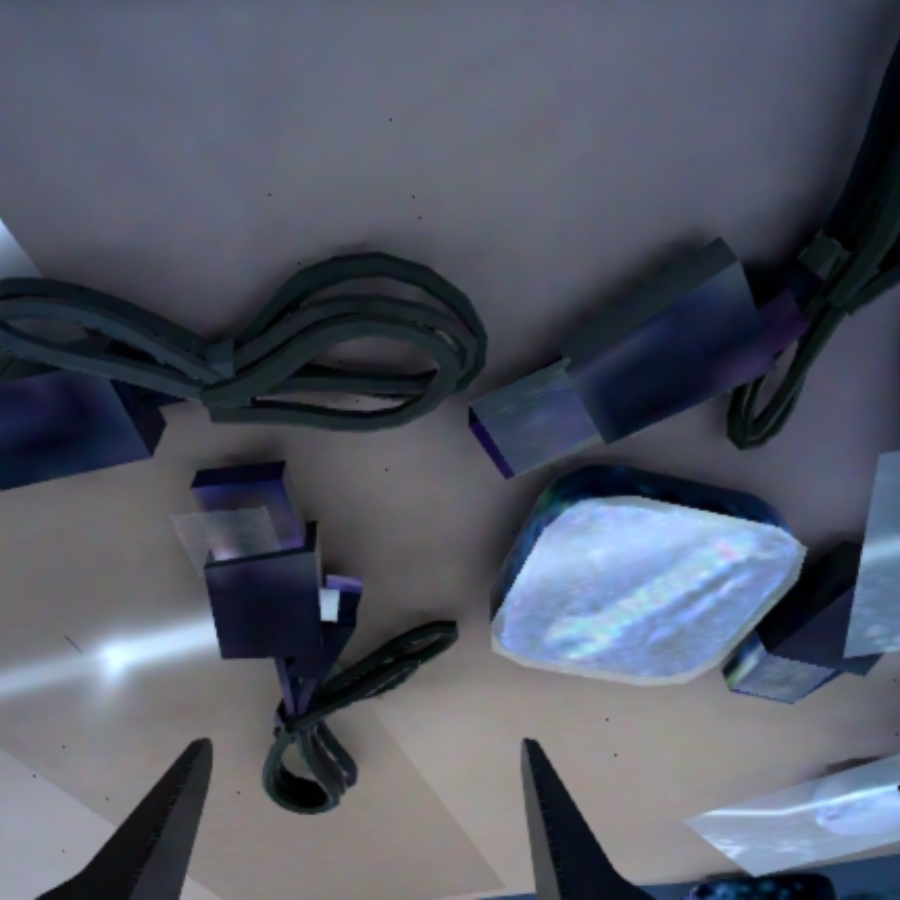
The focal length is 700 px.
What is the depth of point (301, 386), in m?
0.085
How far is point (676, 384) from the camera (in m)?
0.081
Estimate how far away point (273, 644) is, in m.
0.113
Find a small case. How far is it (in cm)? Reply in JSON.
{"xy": [642, 536], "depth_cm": 9.7}
